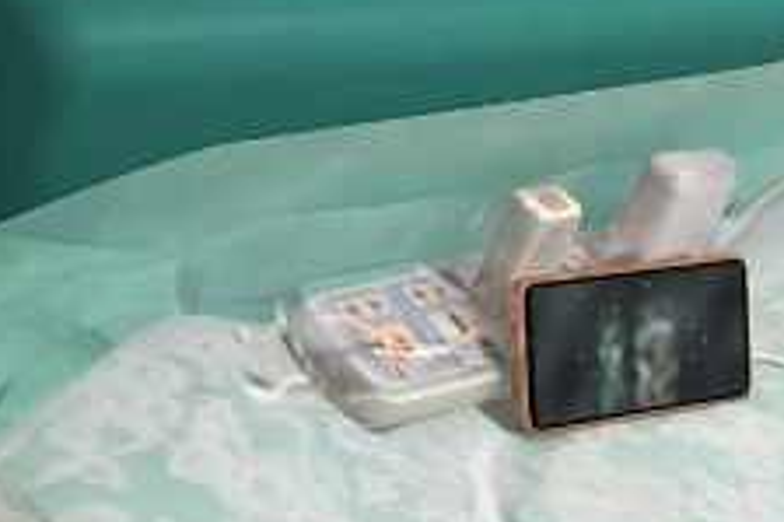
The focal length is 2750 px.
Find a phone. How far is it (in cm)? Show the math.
Pixel: (680, 313)
Edges: (621, 266), (640, 419)
Size in the image = sqrt((640 - 621)^2 + (419 - 266)^2) = 154 px
True size: about 7.5 cm
Depth = focal length * true size / size in the image = 2750 * 7.5 / 154 = 133.9 cm
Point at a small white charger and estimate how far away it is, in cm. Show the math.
Pixel: (551, 218)
Edges: (497, 321), (553, 185)
Size in the image = sqrt((553 - 497)^2 + (321 - 185)^2) = 147 px
True size: about 6.9 cm
Depth = focal length * true size / size in the image = 2750 * 6.9 / 147 = 129.1 cm
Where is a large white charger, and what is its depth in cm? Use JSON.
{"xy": [677, 194], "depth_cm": 132.6}
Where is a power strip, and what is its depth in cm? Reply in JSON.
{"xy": [435, 341], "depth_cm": 128.5}
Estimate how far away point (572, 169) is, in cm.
138.8
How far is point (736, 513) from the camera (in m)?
1.293
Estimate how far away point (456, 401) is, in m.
1.286
